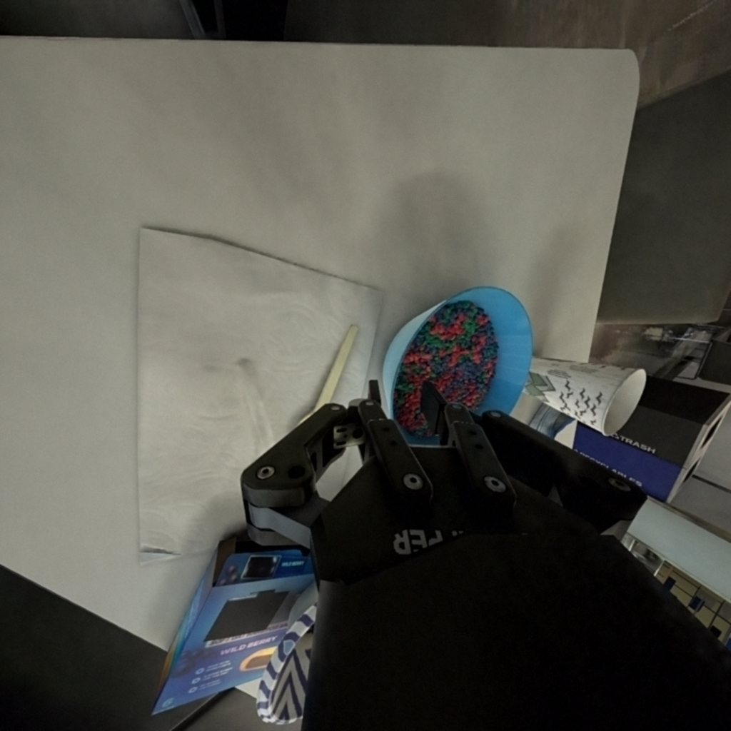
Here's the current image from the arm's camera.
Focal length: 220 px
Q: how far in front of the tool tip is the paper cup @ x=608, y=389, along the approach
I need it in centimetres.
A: Around 7.3 centimetres
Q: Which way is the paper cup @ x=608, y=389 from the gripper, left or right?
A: Right
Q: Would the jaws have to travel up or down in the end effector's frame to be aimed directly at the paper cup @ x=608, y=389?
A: Down
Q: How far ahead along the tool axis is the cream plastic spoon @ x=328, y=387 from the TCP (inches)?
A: Around 1.6 inches
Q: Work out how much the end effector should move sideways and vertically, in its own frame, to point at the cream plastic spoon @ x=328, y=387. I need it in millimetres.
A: 61 millimetres left and 14 millimetres down
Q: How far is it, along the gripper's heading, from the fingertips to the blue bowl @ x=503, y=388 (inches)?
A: Around 3.3 inches
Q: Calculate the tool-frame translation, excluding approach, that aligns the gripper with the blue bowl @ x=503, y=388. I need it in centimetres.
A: 13.7 centimetres right and 3.6 centimetres down
